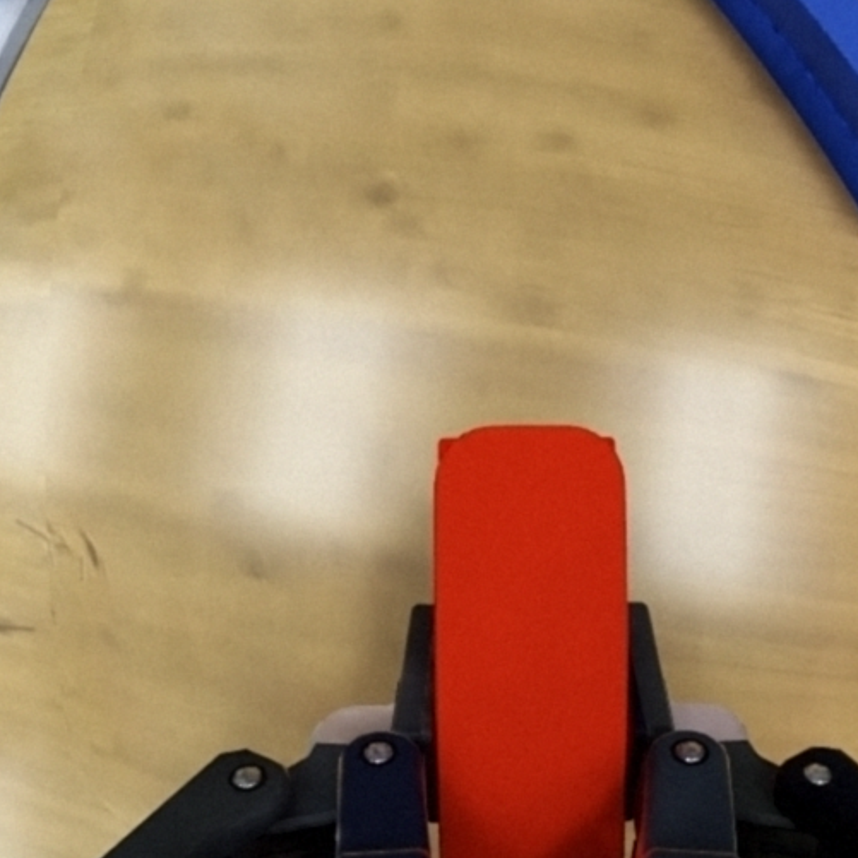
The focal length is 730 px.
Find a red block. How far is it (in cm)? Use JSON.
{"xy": [511, 769], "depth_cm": 10.3}
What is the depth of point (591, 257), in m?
0.220
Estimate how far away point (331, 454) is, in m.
0.216
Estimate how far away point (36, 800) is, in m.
0.208
